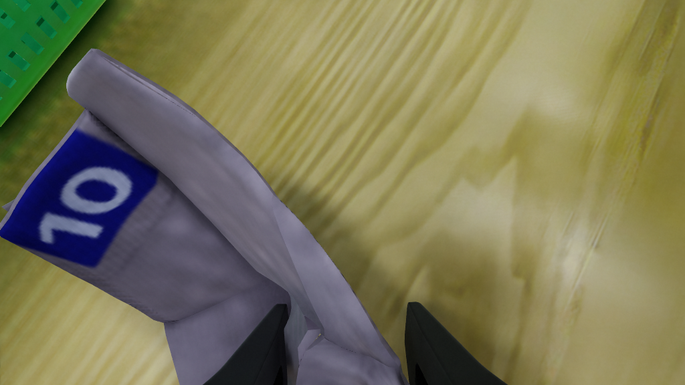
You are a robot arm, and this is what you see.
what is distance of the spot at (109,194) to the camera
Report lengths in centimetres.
about 8.4 cm
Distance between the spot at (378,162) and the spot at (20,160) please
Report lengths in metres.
about 0.136 m
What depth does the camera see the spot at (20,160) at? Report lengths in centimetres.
about 15.9 cm
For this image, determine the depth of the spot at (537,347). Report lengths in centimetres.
about 13.8 cm
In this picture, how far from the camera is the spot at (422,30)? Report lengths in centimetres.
about 17.2 cm
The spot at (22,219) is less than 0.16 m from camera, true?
yes
